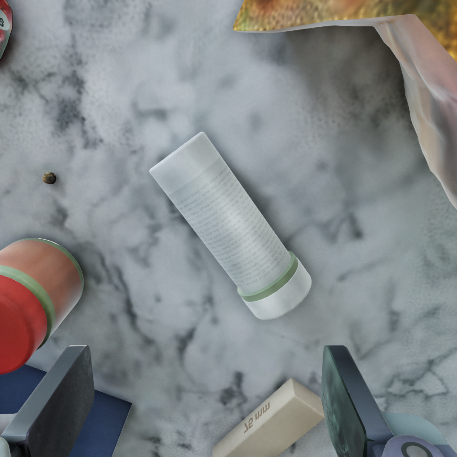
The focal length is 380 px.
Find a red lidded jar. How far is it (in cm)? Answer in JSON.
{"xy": [49, 261], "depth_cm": 17.9}
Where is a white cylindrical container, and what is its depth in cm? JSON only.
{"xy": [254, 249], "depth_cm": 16.3}
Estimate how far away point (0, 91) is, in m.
0.171
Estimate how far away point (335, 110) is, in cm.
17.0
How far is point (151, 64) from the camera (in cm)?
16.5
